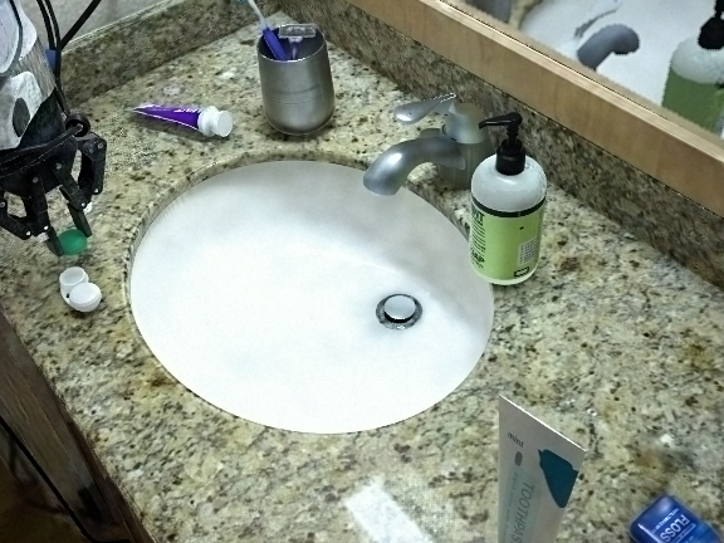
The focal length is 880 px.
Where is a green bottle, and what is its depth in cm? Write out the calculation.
Location: (497, 213)
Opposite edges: (470, 218), (542, 221)
Size in the image = √((542 - 470)² + (221 - 218)²) = 72 px
True size ≈ 6.6 cm
Depth = focal length × true size / size in the image = 880 × 6.6 / 72 = 80.7 cm
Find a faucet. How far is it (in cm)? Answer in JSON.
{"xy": [458, 126], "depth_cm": 91.4}
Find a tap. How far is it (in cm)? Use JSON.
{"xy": [460, 167], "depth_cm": 94.4}
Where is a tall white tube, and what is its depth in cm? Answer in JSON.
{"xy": [529, 517], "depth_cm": 58.4}
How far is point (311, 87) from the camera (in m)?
1.001
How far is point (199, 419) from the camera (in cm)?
79.0
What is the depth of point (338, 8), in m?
1.134
